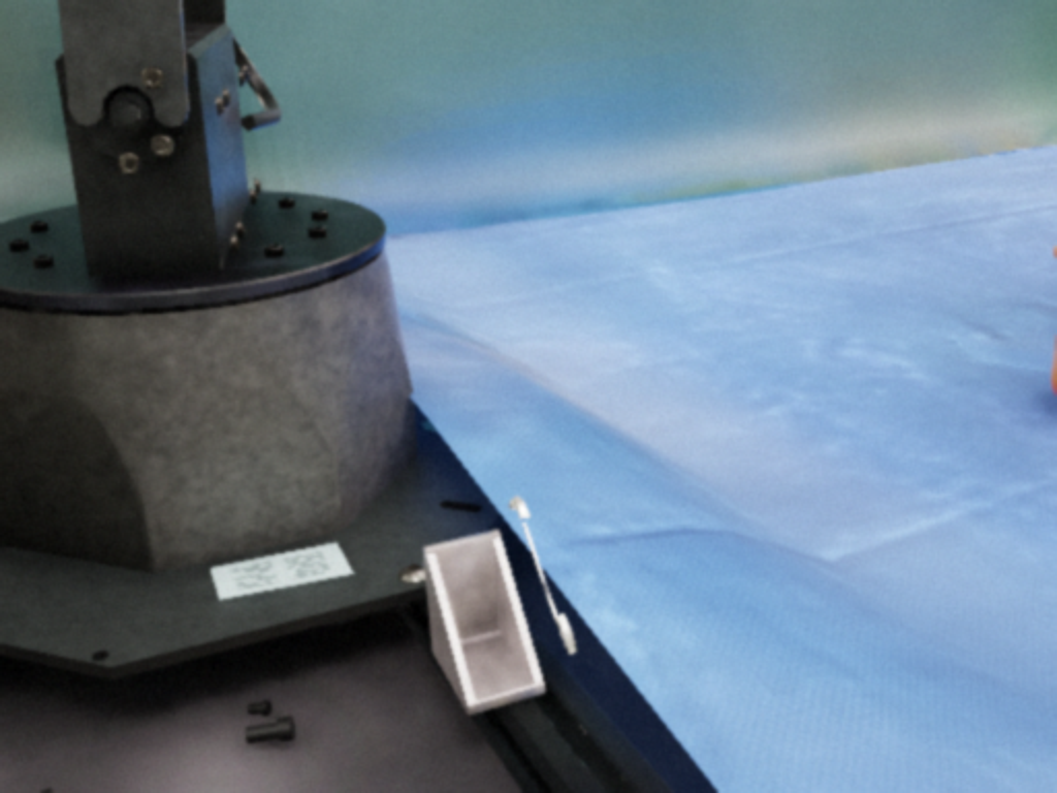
Input: what length is the bracket near (465, 589)
[A] 0.039 metres [B] 0.061 metres [C] 0.025 metres [D] 0.016 metres
Output: A
Input: Tell me the width of the bracket near (465, 589) in the real world. (in meters)
Output: 0.023 metres.
Input: what's the real distance the small screw near (281, 734) to the bracket near (465, 589)
[A] 0.021 metres [B] 0.035 metres [C] 0.058 metres
Output: C
Input: Where along the depth axis is the small screw near (281, 734), counting from the camera?
[A] 0.171 metres [B] 0.472 metres [C] 0.284 metres [D] 0.784 metres
Output: C
